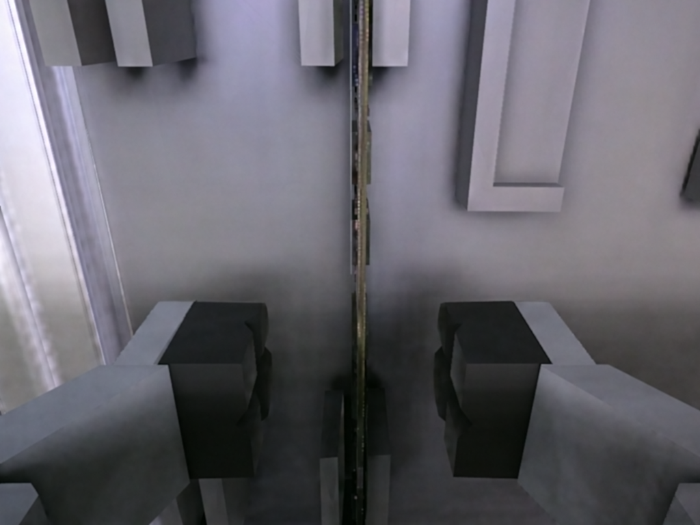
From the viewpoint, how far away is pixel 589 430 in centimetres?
5.0

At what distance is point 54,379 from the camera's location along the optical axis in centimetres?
13.1

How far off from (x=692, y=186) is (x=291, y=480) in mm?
121

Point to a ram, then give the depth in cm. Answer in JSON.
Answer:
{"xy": [360, 171], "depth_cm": 6.9}

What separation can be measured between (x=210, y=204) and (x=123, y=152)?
2.0cm

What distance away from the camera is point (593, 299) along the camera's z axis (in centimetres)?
11.3

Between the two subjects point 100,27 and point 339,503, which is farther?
point 339,503

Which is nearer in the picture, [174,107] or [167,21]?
[167,21]

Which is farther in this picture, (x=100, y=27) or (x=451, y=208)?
(x=451, y=208)

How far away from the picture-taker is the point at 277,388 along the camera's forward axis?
4.86 inches

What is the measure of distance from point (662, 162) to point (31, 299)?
0.146 m

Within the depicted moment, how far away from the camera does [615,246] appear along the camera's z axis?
0.107 metres

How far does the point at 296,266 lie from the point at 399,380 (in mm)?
40

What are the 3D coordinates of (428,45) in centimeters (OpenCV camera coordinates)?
(1.5, -4.0, 9.0)

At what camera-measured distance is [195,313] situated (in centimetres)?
6.4

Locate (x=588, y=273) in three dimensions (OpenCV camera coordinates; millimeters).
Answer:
(54, 2, 110)

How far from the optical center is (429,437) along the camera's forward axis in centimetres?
13.0

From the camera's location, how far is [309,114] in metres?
0.095
